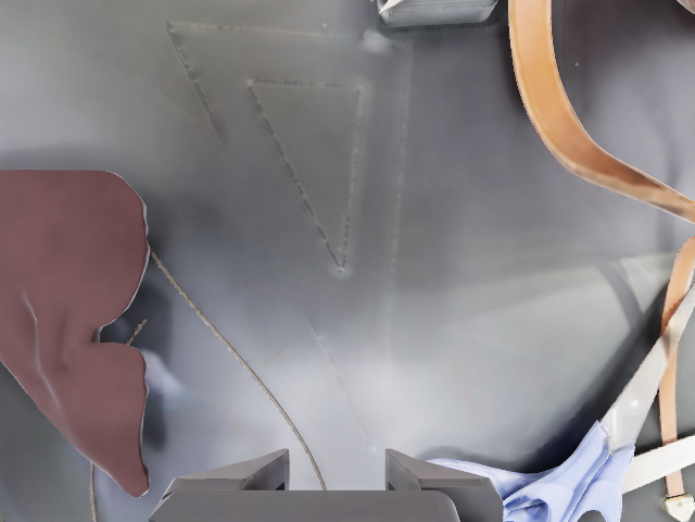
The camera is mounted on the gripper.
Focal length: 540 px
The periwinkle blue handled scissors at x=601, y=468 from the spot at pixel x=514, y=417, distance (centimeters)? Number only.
5
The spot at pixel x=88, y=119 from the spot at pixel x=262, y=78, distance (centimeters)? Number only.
9
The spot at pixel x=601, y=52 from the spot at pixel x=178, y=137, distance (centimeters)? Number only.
22
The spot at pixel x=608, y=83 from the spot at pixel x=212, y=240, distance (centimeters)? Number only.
22
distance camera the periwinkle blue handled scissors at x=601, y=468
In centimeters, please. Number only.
26
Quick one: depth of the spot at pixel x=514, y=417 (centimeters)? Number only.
28
